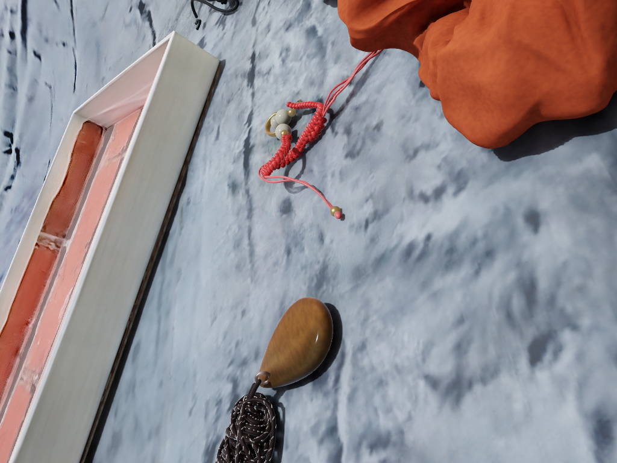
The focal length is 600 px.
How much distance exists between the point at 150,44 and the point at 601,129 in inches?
20.52

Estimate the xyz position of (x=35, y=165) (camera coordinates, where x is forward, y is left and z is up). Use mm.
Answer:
(868, 397, 96)

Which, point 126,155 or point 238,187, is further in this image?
point 126,155

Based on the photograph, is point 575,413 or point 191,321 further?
point 191,321

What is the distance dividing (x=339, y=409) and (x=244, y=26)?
27.8 centimetres

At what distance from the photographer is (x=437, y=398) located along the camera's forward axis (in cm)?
15.6

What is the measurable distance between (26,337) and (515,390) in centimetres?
48.5

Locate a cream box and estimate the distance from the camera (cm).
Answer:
(55, 366), 31.4 cm

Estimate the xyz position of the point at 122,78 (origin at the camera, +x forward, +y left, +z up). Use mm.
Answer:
(449, 140, 115)

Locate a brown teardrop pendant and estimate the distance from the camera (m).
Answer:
(286, 355), 0.199 m

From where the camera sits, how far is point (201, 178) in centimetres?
34.1

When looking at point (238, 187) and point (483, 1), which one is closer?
point (483, 1)

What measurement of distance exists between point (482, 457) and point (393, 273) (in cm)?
6.2

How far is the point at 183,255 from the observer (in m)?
0.32

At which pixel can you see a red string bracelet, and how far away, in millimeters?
[314,126], 244 millimeters

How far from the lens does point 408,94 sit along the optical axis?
0.21 meters

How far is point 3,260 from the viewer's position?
82.0 cm

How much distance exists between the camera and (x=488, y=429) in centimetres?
14.1

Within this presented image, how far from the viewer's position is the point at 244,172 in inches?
11.63

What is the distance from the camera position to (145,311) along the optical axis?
340 mm
